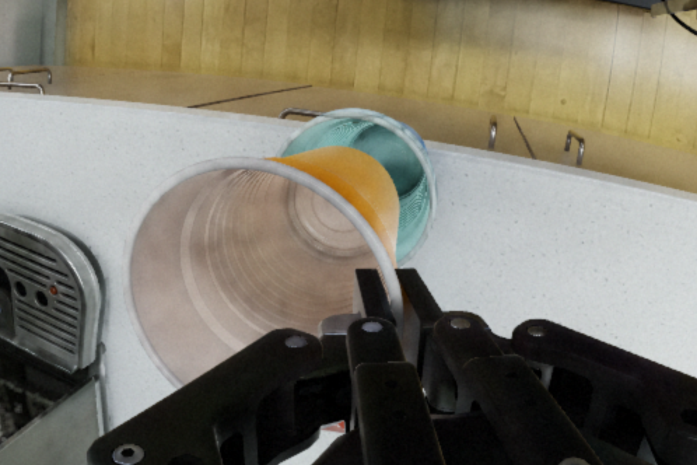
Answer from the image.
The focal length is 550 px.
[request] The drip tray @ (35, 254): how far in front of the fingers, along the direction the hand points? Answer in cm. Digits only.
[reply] 32
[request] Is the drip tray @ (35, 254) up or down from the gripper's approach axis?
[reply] down
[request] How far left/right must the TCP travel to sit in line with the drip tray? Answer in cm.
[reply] left by 28
